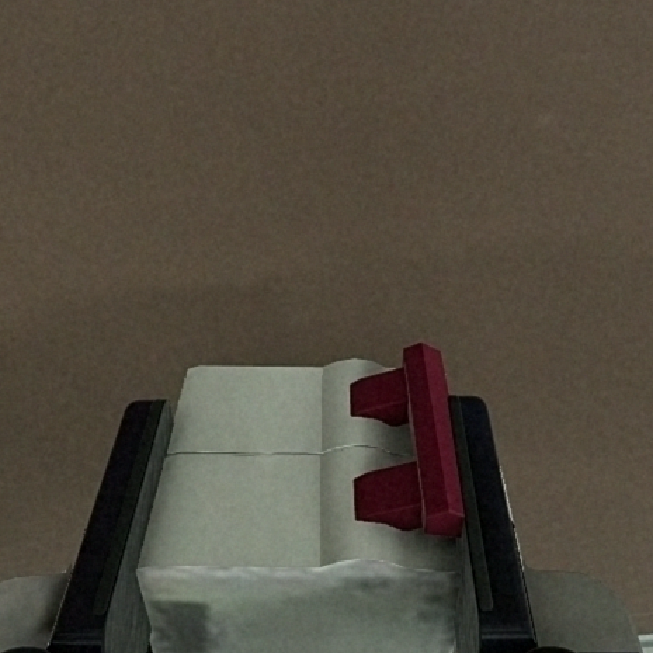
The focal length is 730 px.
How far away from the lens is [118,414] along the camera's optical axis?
217 mm

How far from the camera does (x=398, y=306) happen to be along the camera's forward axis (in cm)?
18.2

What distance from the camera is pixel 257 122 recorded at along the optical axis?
147 mm

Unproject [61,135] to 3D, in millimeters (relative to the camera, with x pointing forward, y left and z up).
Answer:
(151, 56, 41)

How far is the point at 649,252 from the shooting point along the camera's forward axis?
167mm

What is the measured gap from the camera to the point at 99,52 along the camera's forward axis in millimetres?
137

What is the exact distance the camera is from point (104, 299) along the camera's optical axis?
18.5cm

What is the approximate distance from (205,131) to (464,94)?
0.054 meters

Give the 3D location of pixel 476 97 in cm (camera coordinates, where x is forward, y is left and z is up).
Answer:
(14.0, -3.0, 4.7)

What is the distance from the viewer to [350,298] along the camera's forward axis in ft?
0.594

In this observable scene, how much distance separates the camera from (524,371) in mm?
197

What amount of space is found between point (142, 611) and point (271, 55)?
96mm
